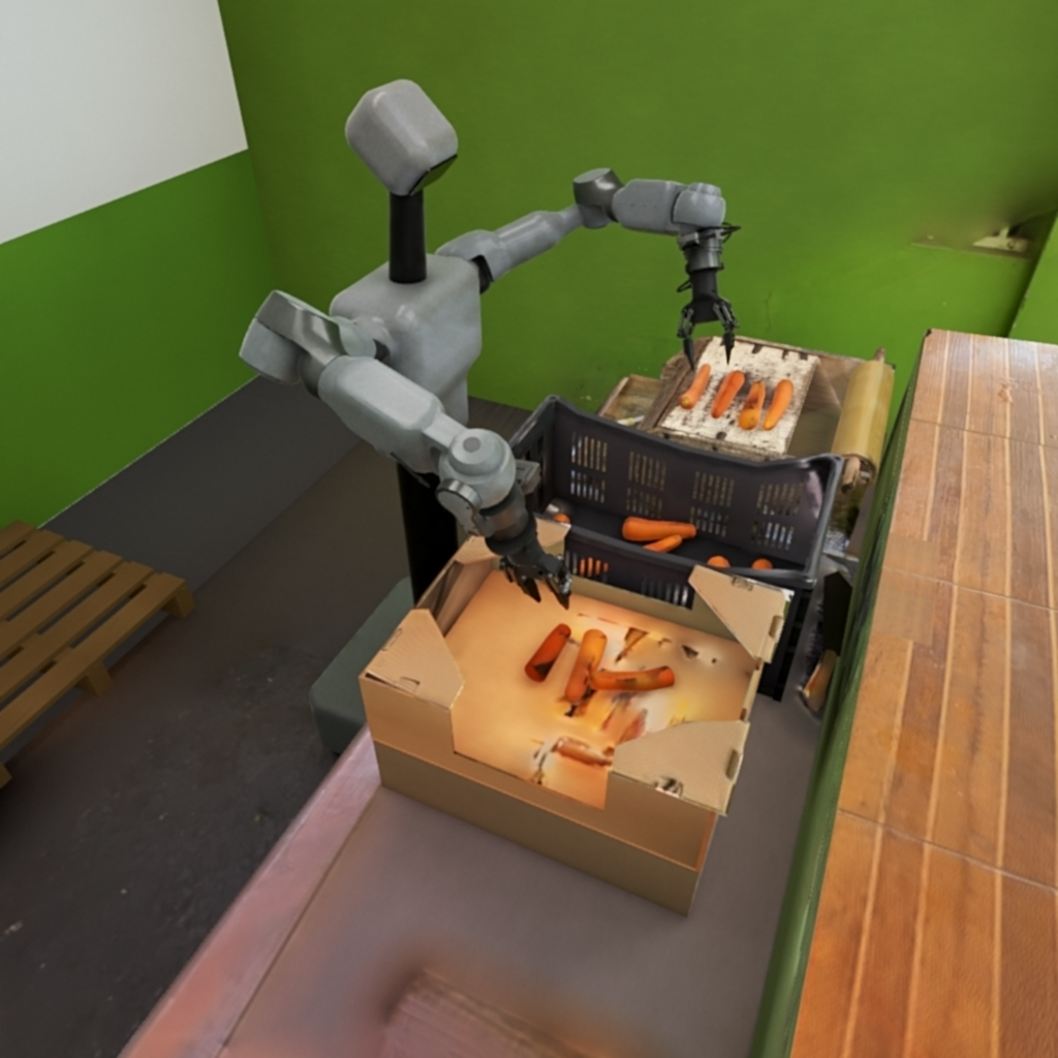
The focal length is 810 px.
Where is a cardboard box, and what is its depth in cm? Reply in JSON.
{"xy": [411, 781], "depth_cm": 118.6}
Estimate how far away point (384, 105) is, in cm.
129.3
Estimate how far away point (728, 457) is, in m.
1.54
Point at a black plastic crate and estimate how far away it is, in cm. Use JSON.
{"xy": [801, 560], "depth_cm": 159.6}
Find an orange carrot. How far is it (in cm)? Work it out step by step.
Pixel: (640, 529)
Endpoints: (623, 529), (695, 529)
Size in the image = 695 − 623 = 72 px
Physical size ≈ 14.4 cm
Distance = focal length × physical size / size in the image = 810 × 14.4 / 72 = 162.0 cm
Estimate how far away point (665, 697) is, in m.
1.21
